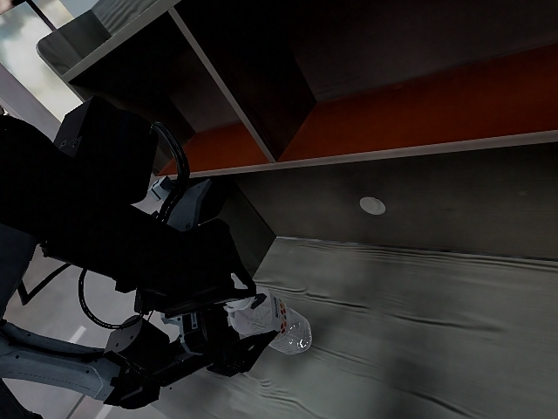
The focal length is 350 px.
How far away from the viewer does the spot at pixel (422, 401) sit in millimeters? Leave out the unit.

484

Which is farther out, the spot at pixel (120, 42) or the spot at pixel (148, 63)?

spot at pixel (148, 63)

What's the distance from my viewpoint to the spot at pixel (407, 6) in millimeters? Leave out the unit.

365

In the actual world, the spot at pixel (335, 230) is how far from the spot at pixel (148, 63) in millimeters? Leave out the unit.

492

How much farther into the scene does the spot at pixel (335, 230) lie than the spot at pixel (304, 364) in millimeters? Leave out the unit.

146

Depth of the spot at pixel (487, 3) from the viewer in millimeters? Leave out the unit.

331

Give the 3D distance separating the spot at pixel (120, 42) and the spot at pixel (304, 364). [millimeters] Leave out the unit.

562

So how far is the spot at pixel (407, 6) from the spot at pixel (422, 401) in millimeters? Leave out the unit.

499

